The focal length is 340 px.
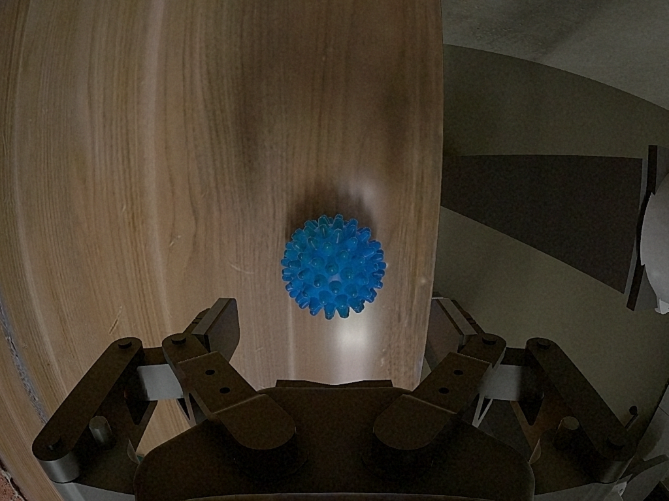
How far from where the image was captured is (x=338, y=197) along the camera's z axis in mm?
244

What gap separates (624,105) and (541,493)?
165.1cm

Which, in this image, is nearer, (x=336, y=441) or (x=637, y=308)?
(x=336, y=441)

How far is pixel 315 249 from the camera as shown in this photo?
0.199 m

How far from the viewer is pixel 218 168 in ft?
0.781

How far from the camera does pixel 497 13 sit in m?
0.688

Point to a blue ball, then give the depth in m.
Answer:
[313, 270], 0.198 m

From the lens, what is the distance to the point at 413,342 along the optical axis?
273 millimetres

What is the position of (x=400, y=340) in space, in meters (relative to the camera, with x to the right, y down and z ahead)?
(0.054, 0.074, 0.272)

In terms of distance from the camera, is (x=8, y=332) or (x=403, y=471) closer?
(x=403, y=471)

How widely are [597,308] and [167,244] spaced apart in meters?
1.652

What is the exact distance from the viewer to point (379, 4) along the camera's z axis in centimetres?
20.7

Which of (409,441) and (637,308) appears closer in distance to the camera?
(409,441)

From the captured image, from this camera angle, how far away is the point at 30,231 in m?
0.249

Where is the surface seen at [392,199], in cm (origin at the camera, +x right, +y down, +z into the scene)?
(4.2, -3.7, 24.4)

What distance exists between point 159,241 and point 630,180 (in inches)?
17.56

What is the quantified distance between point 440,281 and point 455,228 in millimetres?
196

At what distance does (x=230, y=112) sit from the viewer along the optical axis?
228 mm
